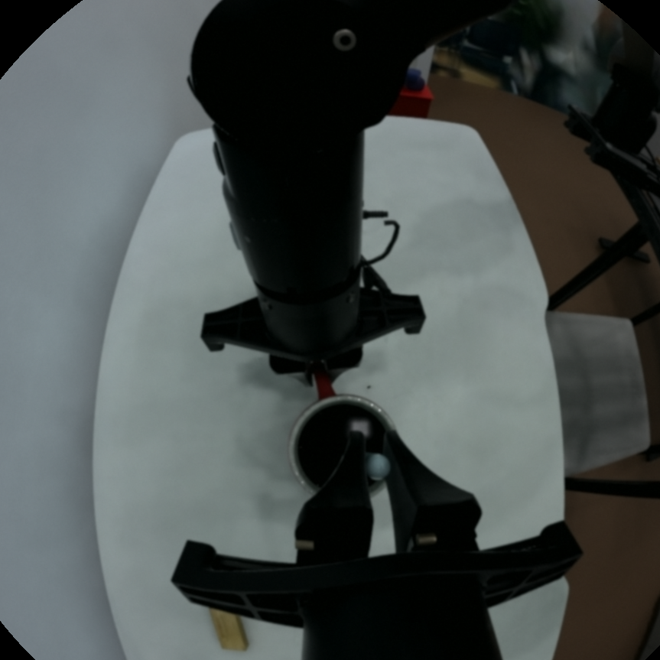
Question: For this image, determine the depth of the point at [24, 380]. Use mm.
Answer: 196mm.

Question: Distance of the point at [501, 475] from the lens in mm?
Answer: 252mm.

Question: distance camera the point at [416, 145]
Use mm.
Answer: 430mm.

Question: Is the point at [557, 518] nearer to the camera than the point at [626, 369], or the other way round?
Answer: The point at [557, 518].

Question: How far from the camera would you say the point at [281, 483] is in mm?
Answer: 259mm.

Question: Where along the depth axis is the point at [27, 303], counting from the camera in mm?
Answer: 207mm.

